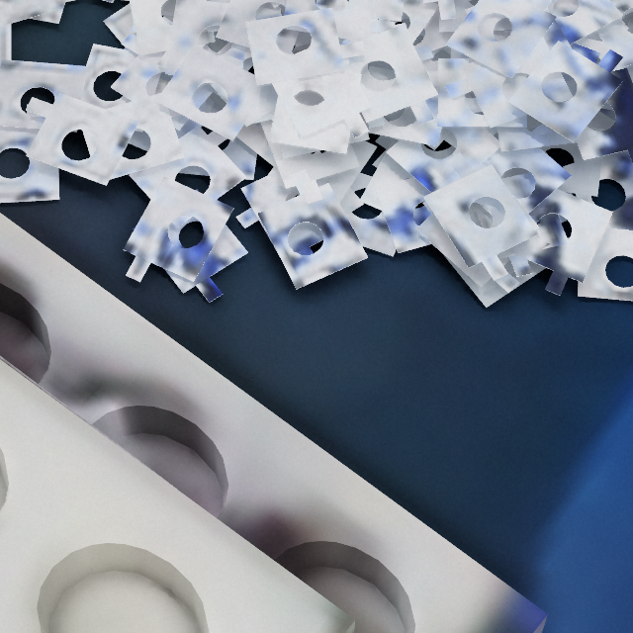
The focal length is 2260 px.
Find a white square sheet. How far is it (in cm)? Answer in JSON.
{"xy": [590, 87], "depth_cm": 40.2}
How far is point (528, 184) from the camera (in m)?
0.406
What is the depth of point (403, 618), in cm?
37.0
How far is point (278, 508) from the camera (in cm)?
37.0
